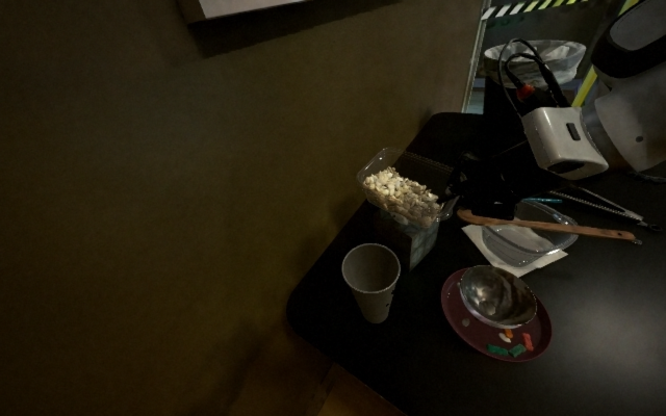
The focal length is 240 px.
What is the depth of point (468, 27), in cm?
128.2
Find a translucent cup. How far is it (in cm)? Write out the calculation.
Location: (373, 281)
Endpoints: (359, 245), (390, 305)
Span in the image = sqrt((390 - 359)^2 + (305 - 245)^2) = 68 px
Real span ≈ 12.9 cm
Depth = focal length * real span / span in the image = 240 * 12.9 / 68 = 45.5 cm
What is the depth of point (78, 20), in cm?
20.1
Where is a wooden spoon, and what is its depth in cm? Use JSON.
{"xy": [577, 230], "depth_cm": 47.6}
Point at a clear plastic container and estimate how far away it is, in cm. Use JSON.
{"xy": [427, 176], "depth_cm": 49.8}
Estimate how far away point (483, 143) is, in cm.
93.3
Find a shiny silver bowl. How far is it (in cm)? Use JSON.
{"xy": [515, 303], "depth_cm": 46.3}
